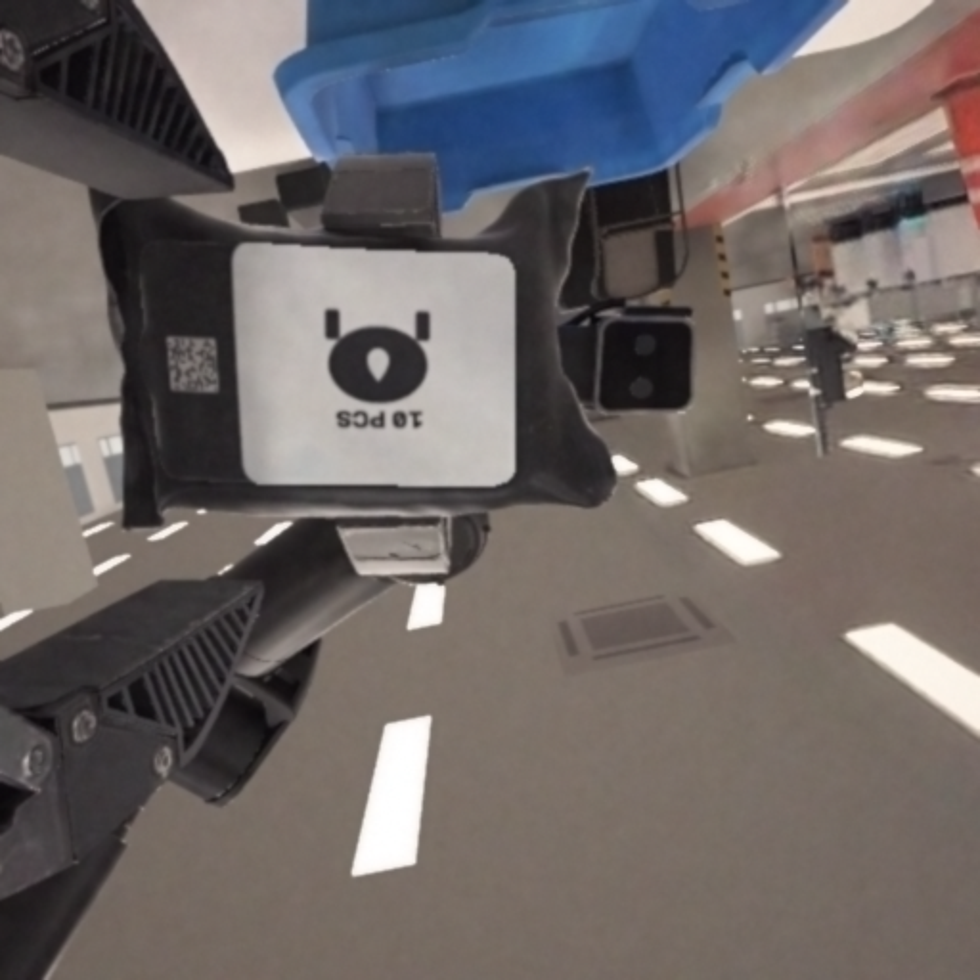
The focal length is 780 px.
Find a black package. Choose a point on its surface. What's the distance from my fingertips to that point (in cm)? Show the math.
Where the fingertips would meet: at (230, 392), depth ≈ 19.2 cm
Black package: at (221, 422), depth ≈ 18.1 cm
Ahead = object depth − fingertip depth = 18.1 − 19.2 = -1.1 cm
Right of the fingertips ≈ 0.2 cm
Down from the fingertips ≈ 0.8 cm
Distance = √(ahead² + right² + down²) = √((-1.1)² + 0.2² + 0.8²) = 1.4 cm
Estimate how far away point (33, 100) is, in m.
0.111
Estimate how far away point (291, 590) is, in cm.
49.2
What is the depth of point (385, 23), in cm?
29.8
